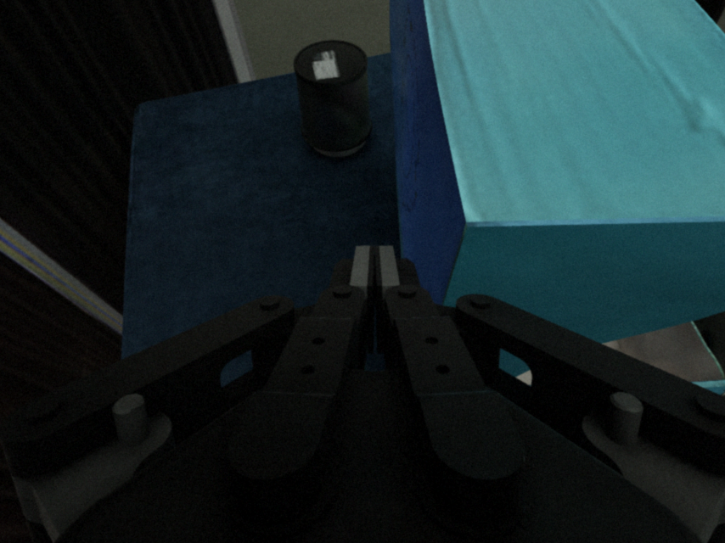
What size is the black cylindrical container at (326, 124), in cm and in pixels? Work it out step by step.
Real size ≈ 12.5 cm
Opposite edges: (328, 40), (337, 151)
Size in pixels = √((337 - 328)² + (151 - 40)²) = 111 px
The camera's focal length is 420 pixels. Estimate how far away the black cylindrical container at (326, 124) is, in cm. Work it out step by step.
Depth = focal length · real size / size in pixels = 420 · 12.5 / 111 = 47.3 cm
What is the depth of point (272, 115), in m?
0.58
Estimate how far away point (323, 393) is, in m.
0.07
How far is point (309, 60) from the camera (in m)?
0.46
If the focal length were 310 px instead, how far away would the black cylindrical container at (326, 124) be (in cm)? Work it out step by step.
Depth = focal length · real size / size in pixels = 310 · 12.5 / 111 = 34.9 cm
